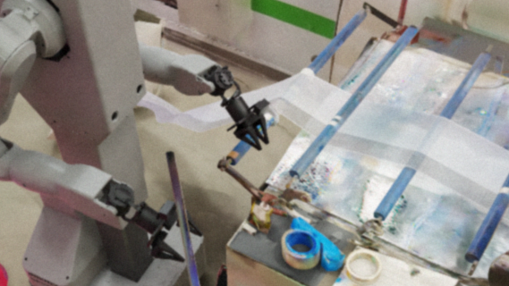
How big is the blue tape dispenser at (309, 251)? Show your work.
Actual size ≈ 16.7 cm
Endpoints: (284, 232), (332, 270)
Apparent size = √((332 − 284)² + (270 − 232)²) = 61 px
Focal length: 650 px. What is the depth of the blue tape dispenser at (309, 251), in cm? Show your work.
Distance = focal length × actual size ÷ apparent size = 650 × 16.7 ÷ 61 = 178.0 cm
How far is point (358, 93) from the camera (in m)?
2.065
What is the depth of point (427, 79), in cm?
224.3
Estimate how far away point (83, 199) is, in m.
1.623
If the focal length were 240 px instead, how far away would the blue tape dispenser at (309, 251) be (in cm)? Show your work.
Distance = focal length × actual size ÷ apparent size = 240 × 16.7 ÷ 61 = 65.7 cm
